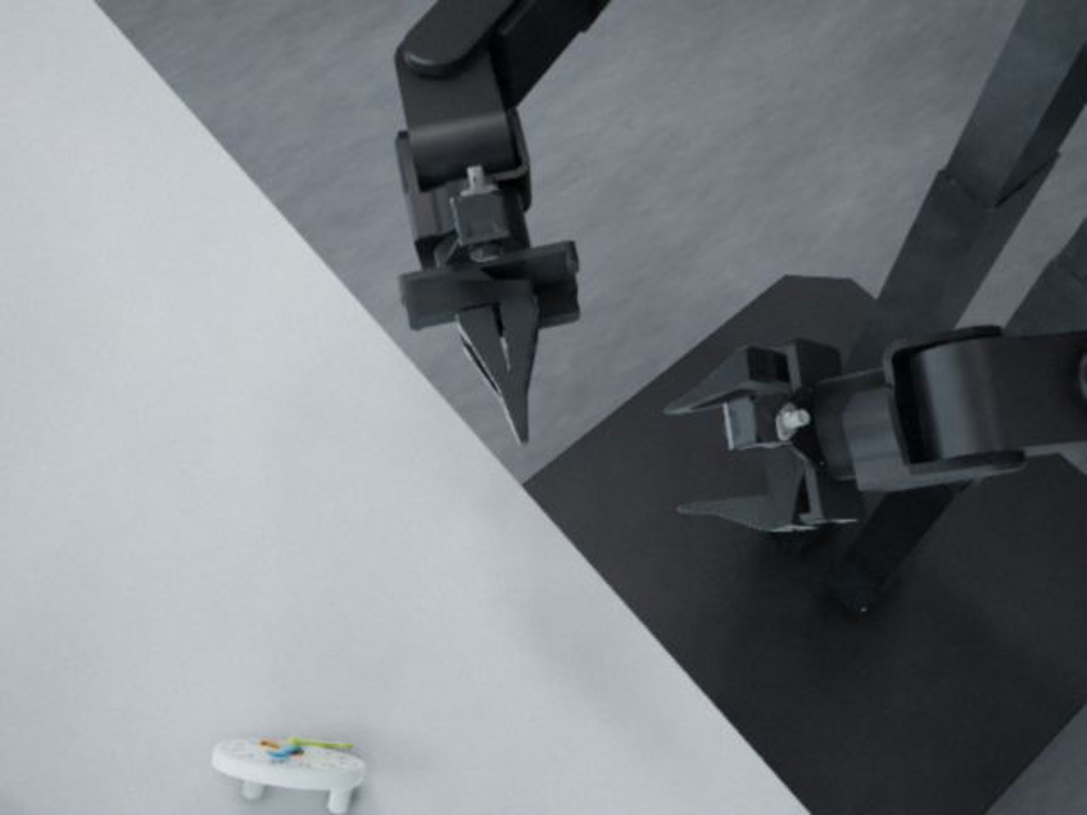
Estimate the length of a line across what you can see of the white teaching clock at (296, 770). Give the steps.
Physical span: about 9.0 cm
Opposite edges: (212, 756), (361, 781)
Span in the image = sqrt((361 - 212)^2 + (781 - 756)^2) = 151 px
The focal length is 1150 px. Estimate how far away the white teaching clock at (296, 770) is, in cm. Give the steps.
Depth = focal length * physical span / span in the image = 1150 * 9.0 / 151 = 68.5 cm
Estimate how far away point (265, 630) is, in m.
0.799
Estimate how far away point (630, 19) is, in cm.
208.2
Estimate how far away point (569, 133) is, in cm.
196.0
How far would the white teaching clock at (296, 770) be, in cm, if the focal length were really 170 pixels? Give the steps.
Depth = focal length * physical span / span in the image = 170 * 9.0 / 151 = 10.1 cm
